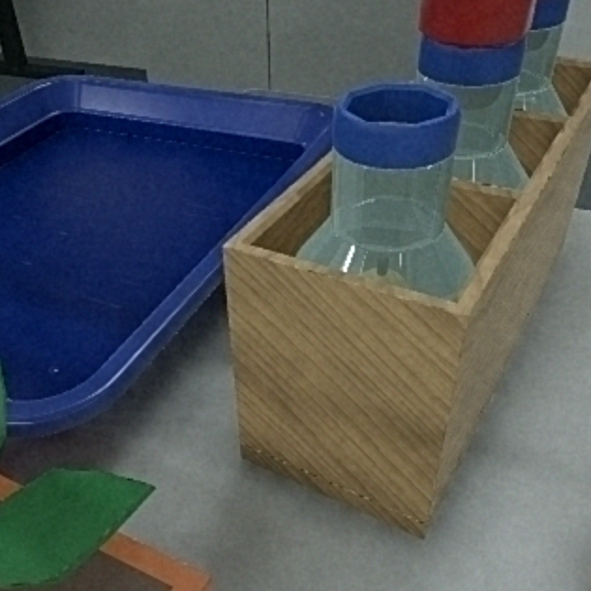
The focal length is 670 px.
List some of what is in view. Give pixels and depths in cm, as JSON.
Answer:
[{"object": "crate", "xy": [316, 349], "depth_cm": 17.7}]

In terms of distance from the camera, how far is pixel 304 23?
6.474 feet

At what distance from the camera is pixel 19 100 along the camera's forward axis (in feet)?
1.400

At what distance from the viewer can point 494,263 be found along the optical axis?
165 millimetres

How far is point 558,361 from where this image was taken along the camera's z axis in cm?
26.4

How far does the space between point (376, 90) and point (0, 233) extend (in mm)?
242

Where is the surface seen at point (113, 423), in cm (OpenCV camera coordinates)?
(-6.7, 4.7, 23.6)

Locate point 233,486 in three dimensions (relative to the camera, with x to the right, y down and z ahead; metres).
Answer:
(-0.021, 0.063, 0.214)

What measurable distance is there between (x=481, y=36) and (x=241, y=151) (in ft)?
0.780

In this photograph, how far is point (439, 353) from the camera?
15.8 centimetres

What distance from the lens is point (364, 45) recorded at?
194.8 centimetres

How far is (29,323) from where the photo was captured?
28.0 cm

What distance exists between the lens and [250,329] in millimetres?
185
